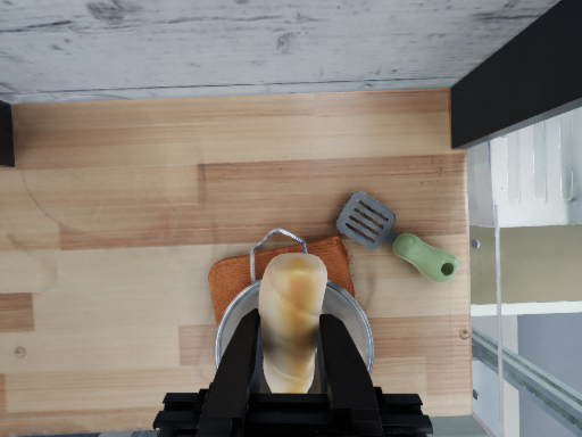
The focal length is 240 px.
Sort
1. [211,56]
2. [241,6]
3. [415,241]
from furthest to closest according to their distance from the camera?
1. [415,241]
2. [211,56]
3. [241,6]

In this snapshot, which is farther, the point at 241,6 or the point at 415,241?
the point at 415,241

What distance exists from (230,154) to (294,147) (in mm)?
48

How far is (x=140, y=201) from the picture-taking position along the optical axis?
173mm

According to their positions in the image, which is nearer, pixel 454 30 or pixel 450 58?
pixel 454 30

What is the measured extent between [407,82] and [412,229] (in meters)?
0.102

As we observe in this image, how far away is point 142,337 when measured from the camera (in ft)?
0.576

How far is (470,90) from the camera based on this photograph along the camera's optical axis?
0.153 m

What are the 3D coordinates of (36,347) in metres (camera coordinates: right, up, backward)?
(-0.190, -0.096, -0.176)

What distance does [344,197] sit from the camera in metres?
0.173

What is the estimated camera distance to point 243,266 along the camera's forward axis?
0.168 meters

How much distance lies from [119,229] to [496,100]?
257mm

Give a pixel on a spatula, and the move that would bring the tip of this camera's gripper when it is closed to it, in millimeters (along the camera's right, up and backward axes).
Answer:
(432, 268), offset (94, 25, -28)

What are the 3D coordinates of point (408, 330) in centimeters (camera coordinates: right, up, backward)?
(8.7, -8.3, -17.5)

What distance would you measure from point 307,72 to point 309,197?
0.080 metres

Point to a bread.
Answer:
(293,343)

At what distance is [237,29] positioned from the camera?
110mm

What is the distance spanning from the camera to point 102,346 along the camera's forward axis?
17.6 cm

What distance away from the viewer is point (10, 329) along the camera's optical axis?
17.6cm
